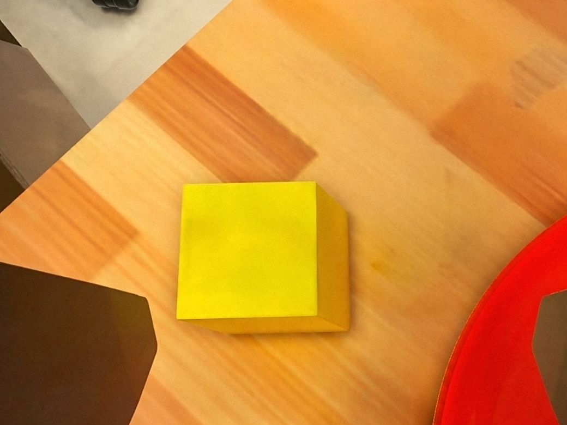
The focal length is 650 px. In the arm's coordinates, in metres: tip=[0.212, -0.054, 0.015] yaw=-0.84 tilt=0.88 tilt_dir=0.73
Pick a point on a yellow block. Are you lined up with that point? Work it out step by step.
Yellow block: pixel (301, 256)
Where the gripper would land if lowered straight down: (345, 375)
Gap right in the picture ≈ -0.012 m
Gap up in the picture ≈ 0.031 m
Picture right, in the arm's axes = (cos(yaw), sin(yaw)) = (cos(-0.84), sin(-0.84)) = (0.667, -0.745)
Picture up, in the arm's axes = (-sin(yaw), cos(yaw)) = (0.745, 0.667)
Move = gap right × picture right + gap up × picture up = -0.012 × (0.667, -0.745) + 0.031 × (0.745, 0.667) = (0.015, 0.030) m
New position = tip + move = (0.212, -0.054) + (0.015, 0.030) = (0.227, -0.024) m
Distance to move = √(0.015² + 0.030²) = 0.034 m
Lined up (within 0.02 m)? 0.034 ≥ 0.02, so no
